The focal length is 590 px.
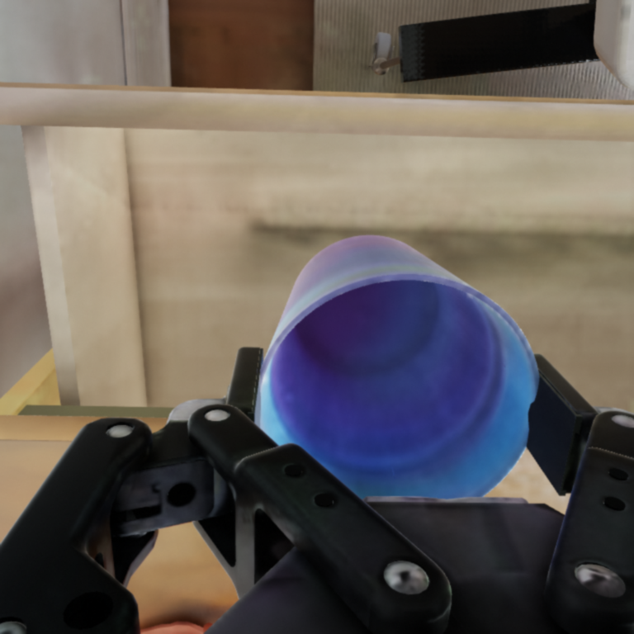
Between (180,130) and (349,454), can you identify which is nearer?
(349,454)

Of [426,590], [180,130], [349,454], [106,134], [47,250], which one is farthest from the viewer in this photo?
[180,130]

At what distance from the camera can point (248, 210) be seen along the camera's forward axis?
453mm

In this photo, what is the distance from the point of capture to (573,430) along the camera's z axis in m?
0.133

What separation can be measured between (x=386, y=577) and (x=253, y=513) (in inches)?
1.21

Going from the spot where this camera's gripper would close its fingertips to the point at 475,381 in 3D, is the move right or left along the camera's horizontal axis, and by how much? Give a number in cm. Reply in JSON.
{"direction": "right", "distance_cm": 3.1}

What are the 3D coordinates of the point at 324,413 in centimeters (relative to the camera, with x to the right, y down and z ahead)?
(0.2, 3.4, 20.5)

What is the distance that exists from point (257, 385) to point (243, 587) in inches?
1.86

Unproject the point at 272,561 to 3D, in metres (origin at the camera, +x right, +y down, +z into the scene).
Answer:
(-0.008, 0.044, 0.104)

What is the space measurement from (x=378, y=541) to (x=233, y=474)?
32mm

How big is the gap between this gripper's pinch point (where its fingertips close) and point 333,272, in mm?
35

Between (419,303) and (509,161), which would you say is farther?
(509,161)

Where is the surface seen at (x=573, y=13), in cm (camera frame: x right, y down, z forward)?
(33.6, -39.8, 76.9)

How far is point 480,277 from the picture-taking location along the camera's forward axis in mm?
475

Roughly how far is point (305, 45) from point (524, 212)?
60.0cm

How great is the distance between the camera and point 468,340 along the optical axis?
19.7 centimetres

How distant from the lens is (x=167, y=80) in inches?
36.01

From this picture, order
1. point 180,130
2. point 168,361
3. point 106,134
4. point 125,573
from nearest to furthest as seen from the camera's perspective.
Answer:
point 125,573 → point 106,134 → point 180,130 → point 168,361

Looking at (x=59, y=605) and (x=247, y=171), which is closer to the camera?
(x=59, y=605)

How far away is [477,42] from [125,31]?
1.499ft

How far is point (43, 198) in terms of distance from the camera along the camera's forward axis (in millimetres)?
313

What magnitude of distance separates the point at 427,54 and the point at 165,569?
73.1 centimetres

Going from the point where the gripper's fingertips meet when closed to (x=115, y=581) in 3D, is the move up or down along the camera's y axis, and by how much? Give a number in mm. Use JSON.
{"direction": "down", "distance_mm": 20}

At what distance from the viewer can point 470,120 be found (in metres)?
0.271

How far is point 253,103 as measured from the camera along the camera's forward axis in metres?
0.262

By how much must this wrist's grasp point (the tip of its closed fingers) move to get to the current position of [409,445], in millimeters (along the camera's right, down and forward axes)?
(10, 27, 18)

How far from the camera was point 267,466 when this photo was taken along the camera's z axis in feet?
0.321
